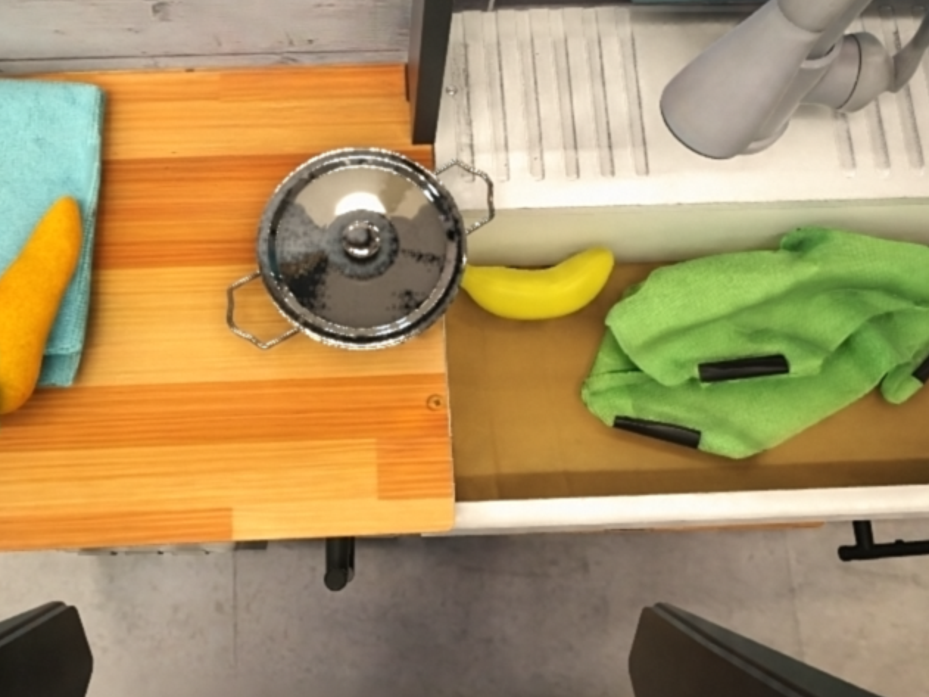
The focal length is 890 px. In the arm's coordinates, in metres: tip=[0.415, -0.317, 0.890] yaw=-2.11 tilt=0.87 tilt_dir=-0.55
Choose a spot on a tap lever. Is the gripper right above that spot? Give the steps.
Tap lever: at (900, 68)
Going straight down, the gripper lands at: (368, 555)
Error right in the image ≈ 0.249 m
Error up in the image ≈ 0.228 m
Image right, in the arm's axes = (cos(yaw), sin(yaw)) = (cos(-2.11), sin(-2.11)) = (-0.513, -0.858)
Image up, in the arm's axes = (-sin(yaw), cos(yaw)) = (0.858, -0.513)
Move = error right · image right + error up · image up = 0.249 · (-0.513, -0.858) + 0.228 · (0.858, -0.513) = (0.068, -0.331) m
New position = tip + move = (0.415, -0.317) + (0.068, -0.331) = (0.483, -0.648) m
Length of the move = √(0.068² + (-0.331)²) = 0.338 m
Lined up (within 0.02 m)? 0.338 ≥ 0.02, so no
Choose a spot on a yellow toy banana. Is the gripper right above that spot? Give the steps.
Yellow toy banana: at (533, 291)
Going straight down, the gripper lands at: (368, 555)
Error right in the image ≈ 0.096 m
Error up in the image ≈ 0.154 m
Image right, in the arm's axes = (cos(yaw), sin(yaw)) = (cos(-2.11), sin(-2.11)) = (-0.513, -0.858)
Image up, in the arm's axes = (-sin(yaw), cos(yaw)) = (0.858, -0.513)
Move = error right · image right + error up · image up = 0.096 · (-0.513, -0.858) + 0.154 · (0.858, -0.513) = (0.083, -0.161) m
New position = tip + move = (0.415, -0.317) + (0.083, -0.161) = (0.498, -0.478) m
Length of the move = √(0.083² + (-0.161)²) = 0.181 m
Lined up (within 0.02 m)? 0.181 ≥ 0.02, so no
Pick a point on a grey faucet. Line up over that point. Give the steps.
Grey faucet: at (698, 115)
Going straight down, the gripper lands at: (368, 555)
Error right in the image ≈ 0.116 m
Error up in the image ≈ 0.158 m
Image right, in the arm's axes = (cos(yaw), sin(yaw)) = (cos(-2.11), sin(-2.11)) = (-0.513, -0.858)
Image up, in the arm's axes = (-sin(yaw), cos(yaw)) = (0.858, -0.513)
Move = error right · image right + error up · image up = 0.116 · (-0.513, -0.858) + 0.158 · (0.858, -0.513) = (0.076, -0.181) m
New position = tip + move = (0.415, -0.317) + (0.076, -0.181) = (0.491, -0.498) m
Length of the move = √(0.076² + (-0.181)²) = 0.196 m
Lined up before moving (within 0.02 m)? 0.196 ≥ 0.02, so no
